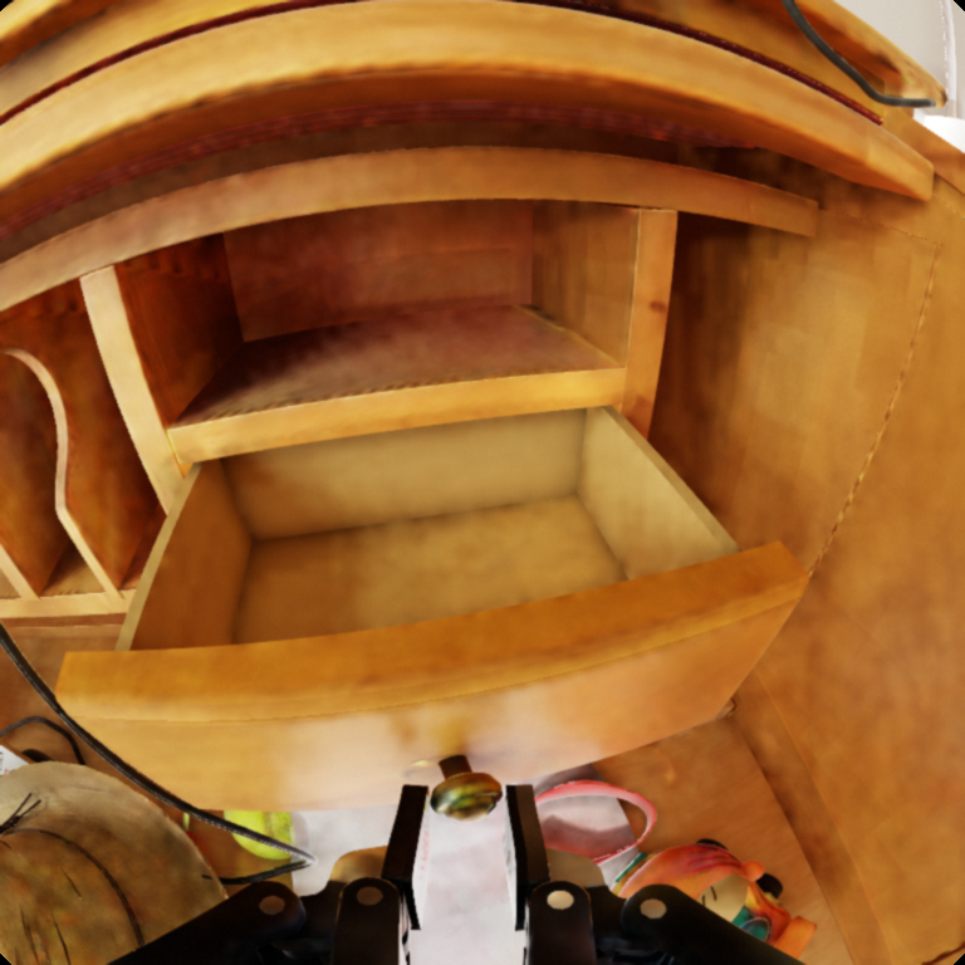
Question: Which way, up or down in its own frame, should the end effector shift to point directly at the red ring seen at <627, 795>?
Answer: Down

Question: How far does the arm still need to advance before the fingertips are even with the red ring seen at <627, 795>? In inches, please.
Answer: 4.7 in

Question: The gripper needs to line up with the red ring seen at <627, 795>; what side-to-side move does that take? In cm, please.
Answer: Right 9.4 cm

